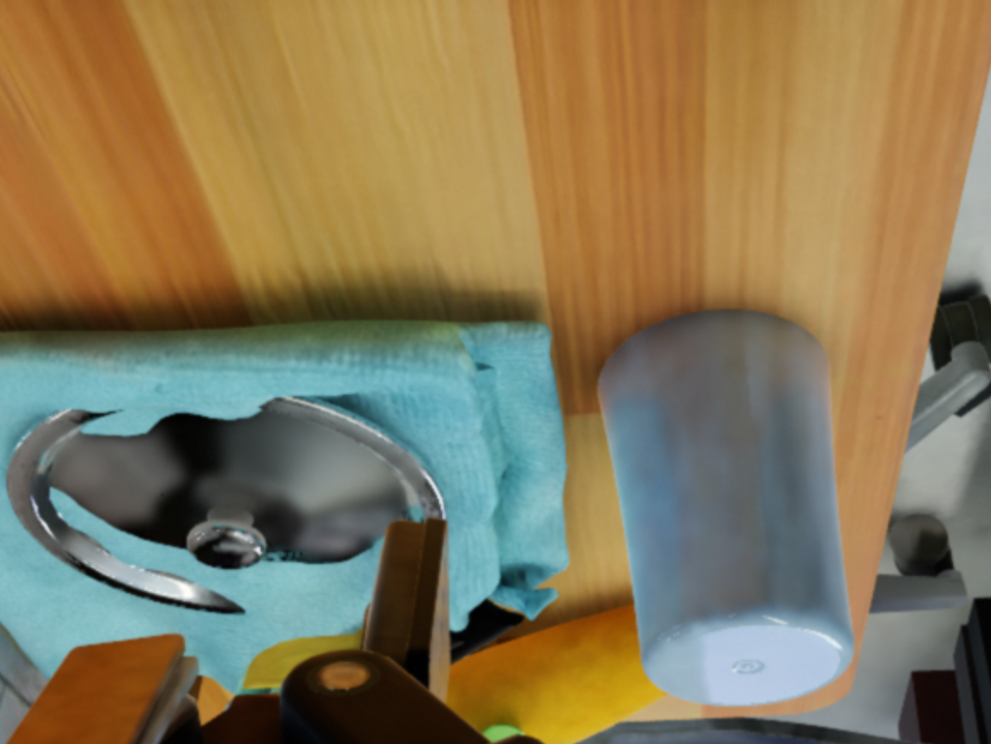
Length of the light blue cup?
(A) 4.6 cm
(B) 7.7 cm
(C) 13.0 cm
B
For a two-finger grasp, how wide is the light blue cup?
(A) 8.9 cm
(B) 4.1 cm
(C) 1.9 cm
(D) 0.9 cm
B
Between the pot lid near [158, 479] and the light blue cup near [727, 384], how far is it?
(A) 28.5 cm
(B) 18.8 cm
(C) 12.4 cm
C
